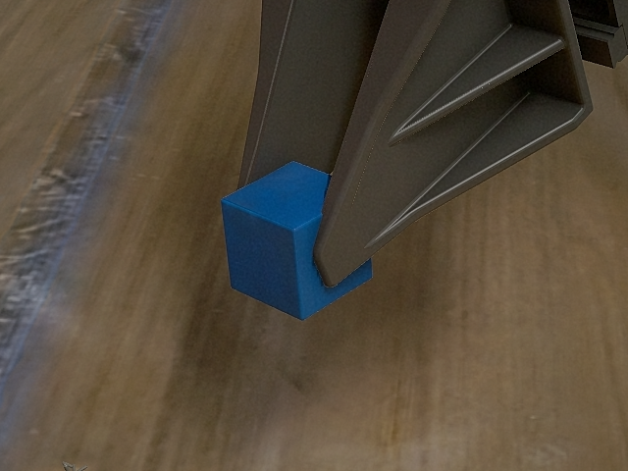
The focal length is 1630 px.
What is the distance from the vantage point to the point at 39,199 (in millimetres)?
561

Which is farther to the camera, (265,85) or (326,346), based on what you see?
(326,346)

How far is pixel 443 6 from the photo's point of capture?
362mm

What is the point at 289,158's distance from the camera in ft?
1.319

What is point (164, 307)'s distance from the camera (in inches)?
19.87

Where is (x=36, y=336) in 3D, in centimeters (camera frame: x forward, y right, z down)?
(49.1, -8.3, 3.0)

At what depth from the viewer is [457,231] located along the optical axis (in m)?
0.546

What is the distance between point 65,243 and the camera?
1.760ft

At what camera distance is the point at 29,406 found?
0.461 metres

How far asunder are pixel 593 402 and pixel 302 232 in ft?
0.431

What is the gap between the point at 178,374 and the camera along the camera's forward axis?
0.475 metres

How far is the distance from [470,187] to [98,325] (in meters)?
0.150

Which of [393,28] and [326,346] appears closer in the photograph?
[393,28]

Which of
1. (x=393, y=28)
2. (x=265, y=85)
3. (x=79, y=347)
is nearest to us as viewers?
(x=393, y=28)

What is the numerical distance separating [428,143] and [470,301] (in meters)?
0.129

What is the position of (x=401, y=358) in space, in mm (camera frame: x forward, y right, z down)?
(483, 26, 36)

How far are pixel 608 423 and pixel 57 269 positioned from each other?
0.598 ft

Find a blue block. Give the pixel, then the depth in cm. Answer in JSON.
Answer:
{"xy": [268, 247], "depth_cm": 38.2}
